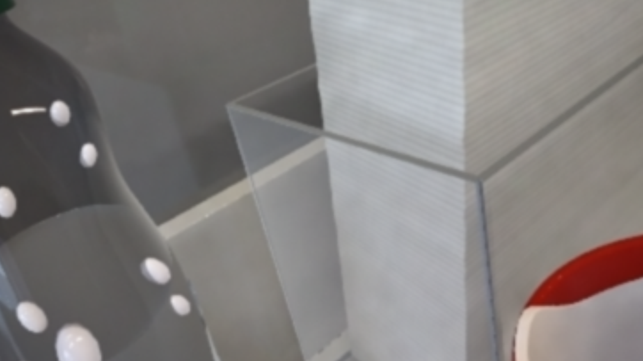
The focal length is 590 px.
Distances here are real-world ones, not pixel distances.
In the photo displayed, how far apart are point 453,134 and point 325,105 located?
0.203 feet

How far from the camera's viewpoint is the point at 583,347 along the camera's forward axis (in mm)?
157

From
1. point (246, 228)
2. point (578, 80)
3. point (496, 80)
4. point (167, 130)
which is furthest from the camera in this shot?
point (246, 228)

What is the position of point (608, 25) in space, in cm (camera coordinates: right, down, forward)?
(9.9, -5.3, 19.8)

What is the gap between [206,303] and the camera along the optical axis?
0.248m

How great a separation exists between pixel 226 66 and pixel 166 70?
2.6 cm

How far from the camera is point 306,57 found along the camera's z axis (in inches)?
10.40

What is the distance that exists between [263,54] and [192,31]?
0.034 m

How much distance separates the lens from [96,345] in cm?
11.9

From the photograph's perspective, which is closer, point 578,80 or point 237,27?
point 578,80

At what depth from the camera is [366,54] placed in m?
0.183

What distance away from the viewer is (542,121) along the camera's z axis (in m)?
0.188

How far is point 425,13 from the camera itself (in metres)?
0.157

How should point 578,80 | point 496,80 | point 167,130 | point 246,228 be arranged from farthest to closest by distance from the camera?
point 246,228 > point 167,130 > point 578,80 > point 496,80

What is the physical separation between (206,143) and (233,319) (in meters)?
0.078

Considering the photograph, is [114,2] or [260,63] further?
[260,63]

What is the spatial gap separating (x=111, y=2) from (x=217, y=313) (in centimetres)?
13.0

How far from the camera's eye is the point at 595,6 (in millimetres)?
189

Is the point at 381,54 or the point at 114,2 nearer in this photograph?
the point at 381,54

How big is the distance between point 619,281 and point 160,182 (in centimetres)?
16.5

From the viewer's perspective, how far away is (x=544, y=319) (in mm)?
141

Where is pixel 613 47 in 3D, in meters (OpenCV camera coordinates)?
(0.105, -0.048, 0.206)

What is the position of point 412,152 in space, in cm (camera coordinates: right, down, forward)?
(2.9, -0.9, 18.3)
